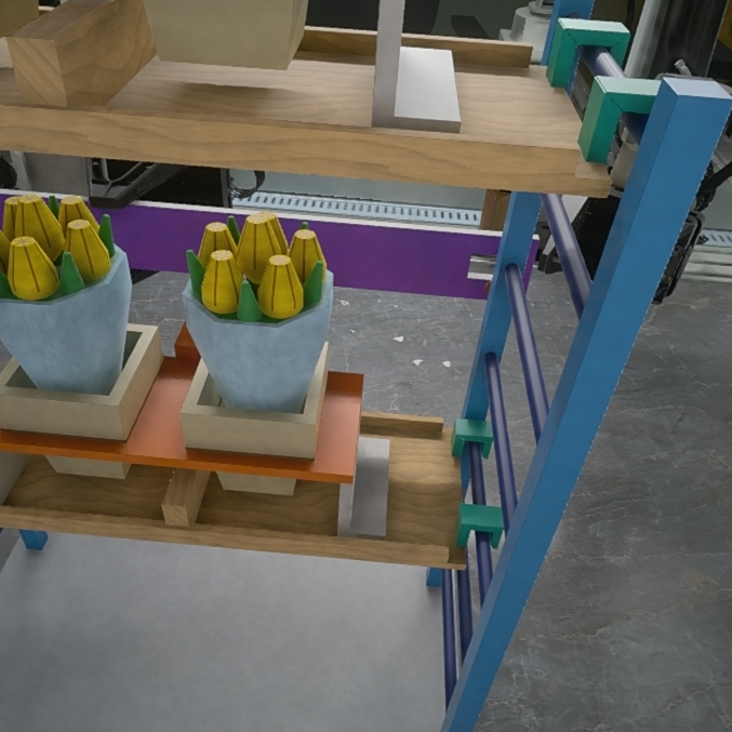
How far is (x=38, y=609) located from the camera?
388 millimetres

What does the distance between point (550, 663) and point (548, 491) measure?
12.46 inches

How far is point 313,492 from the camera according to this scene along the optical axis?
30.3 centimetres

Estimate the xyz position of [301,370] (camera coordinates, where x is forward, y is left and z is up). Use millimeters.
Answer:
(244, 23, -2)

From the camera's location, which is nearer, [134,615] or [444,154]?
[444,154]

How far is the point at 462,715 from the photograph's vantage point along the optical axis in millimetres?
277

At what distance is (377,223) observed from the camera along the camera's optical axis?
30.6cm

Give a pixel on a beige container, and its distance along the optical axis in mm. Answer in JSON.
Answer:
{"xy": [101, 415], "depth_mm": 251}

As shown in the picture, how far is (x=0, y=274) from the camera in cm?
22.1

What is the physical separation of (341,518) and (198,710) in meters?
0.160

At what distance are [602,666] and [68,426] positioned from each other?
1.231ft

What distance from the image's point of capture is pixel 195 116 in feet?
0.463

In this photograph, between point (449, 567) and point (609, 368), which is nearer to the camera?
point (609, 368)

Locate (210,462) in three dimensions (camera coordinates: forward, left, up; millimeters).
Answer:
(256, 59, -37)

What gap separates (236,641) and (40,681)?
0.104m

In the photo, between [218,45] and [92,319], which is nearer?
[218,45]

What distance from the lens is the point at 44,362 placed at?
9.49 inches

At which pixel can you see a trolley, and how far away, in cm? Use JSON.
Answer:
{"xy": [333, 705], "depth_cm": 35.8}

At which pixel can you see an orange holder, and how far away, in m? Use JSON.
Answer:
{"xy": [364, 468], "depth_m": 0.309}

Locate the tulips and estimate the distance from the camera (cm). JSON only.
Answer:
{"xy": [275, 327], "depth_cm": 21.9}

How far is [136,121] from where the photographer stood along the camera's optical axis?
0.140 metres
